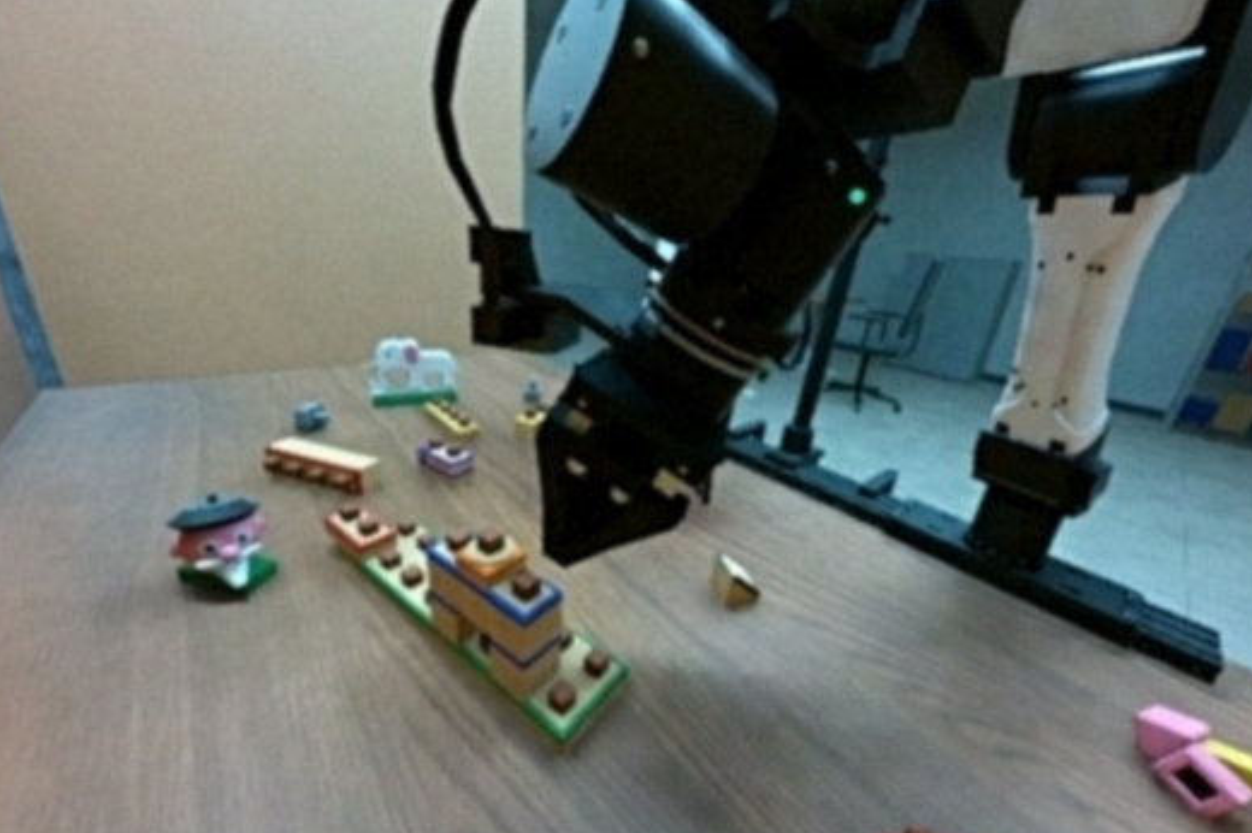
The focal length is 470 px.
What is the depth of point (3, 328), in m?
0.61
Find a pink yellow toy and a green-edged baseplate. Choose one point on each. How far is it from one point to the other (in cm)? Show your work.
Pink yellow toy: at (1190, 764), depth ≈ 27.0 cm
Green-edged baseplate: at (581, 687), depth ≈ 29.3 cm
Offset in the image plane ≈ 35.5 cm
Depth offset = 29.3 - 27.0 = 2.3 cm
Straight-line distance = sqrt(offset in the image plane^2 + depth offset^2) = sqrt(35.5^2 + 2.3^2) = 35.6 cm
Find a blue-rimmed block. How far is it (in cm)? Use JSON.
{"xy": [518, 612], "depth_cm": 26.1}
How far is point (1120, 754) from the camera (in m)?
0.30
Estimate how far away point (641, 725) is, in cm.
29.0
